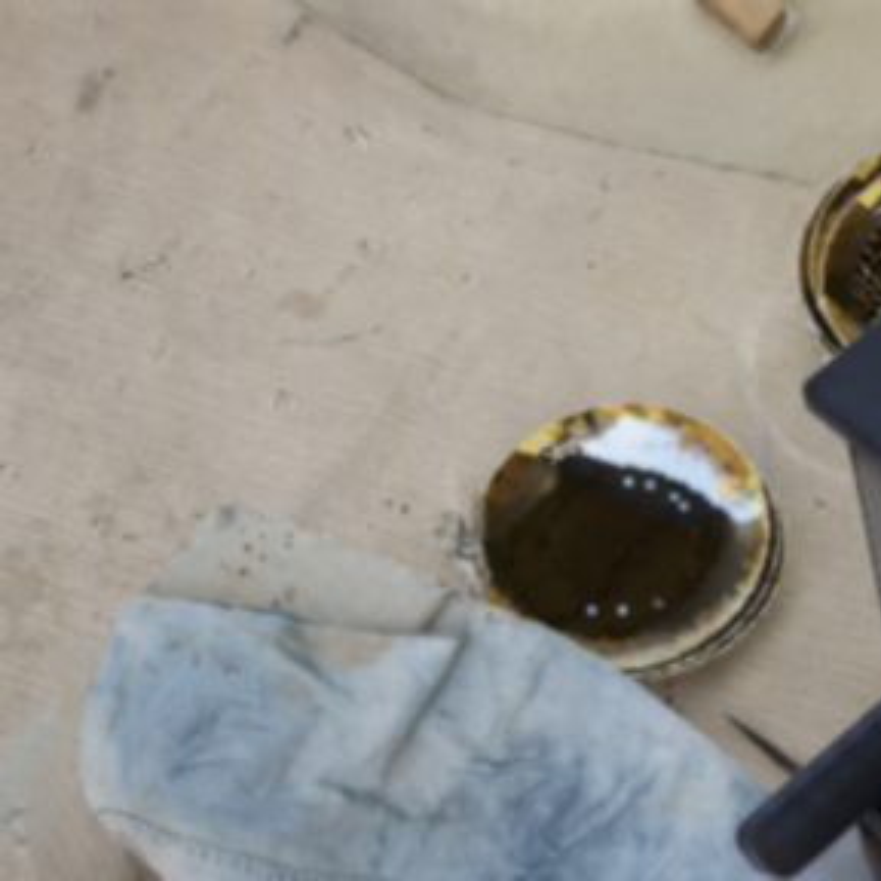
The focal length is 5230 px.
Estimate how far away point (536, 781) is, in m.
3.256
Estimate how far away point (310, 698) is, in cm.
327.1
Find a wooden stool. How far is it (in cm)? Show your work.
Location: (261, 567)
Edges: (174, 544), (470, 597)
Size in pixels = sqrt((470 - 174)^2 + (597 - 544)^2) = 301 px
Real size: about 19.3 cm
Distance from the camera = focal length * real size / size in pixels = 5230 * 19.3 / 301 = 335.3 cm
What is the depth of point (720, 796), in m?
3.249
